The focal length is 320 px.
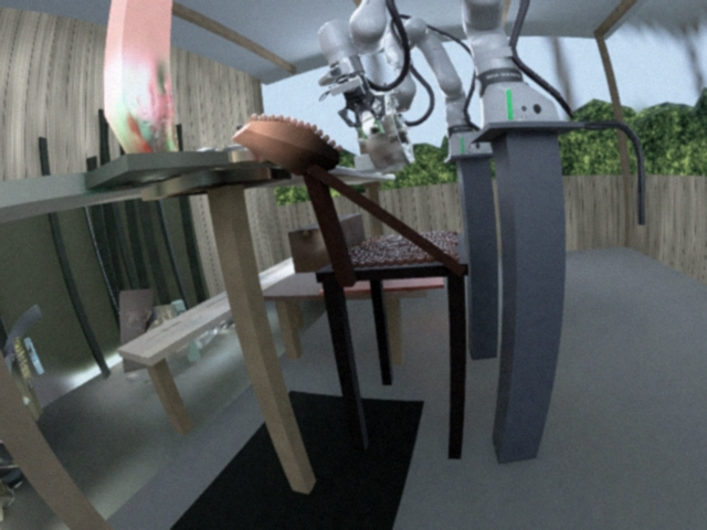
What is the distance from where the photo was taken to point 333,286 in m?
0.866

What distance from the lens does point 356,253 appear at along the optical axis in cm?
98.2

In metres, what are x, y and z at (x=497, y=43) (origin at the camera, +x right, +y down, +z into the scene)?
(0.334, -0.513, 0.552)

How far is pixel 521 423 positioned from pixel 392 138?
0.909 meters

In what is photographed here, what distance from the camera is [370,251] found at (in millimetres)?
987

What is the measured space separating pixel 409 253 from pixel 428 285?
0.550 meters

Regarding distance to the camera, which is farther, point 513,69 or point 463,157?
point 463,157

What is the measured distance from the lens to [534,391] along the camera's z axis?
0.738 metres

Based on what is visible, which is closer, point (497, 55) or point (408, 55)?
point (497, 55)

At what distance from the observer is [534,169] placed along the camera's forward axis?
61.6cm

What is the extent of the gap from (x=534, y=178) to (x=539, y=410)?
652 mm

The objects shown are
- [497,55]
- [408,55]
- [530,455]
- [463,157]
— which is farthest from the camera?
[463,157]

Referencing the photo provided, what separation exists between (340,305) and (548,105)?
750 mm

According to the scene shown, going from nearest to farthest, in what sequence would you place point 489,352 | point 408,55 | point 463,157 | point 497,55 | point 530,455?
point 497,55
point 408,55
point 530,455
point 463,157
point 489,352

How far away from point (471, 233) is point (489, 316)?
1.373 feet

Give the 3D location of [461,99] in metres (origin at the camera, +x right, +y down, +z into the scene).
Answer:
(0.494, -0.757, 1.254)

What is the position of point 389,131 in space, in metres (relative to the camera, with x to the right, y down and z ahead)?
(0.099, -0.367, 0.815)

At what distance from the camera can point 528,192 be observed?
631 millimetres

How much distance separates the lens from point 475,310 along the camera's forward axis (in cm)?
142.6

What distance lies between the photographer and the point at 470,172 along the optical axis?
1.284 m

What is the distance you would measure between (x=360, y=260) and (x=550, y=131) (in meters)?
0.600

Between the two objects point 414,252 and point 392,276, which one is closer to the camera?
point 392,276

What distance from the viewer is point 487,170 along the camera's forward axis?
49.81 inches
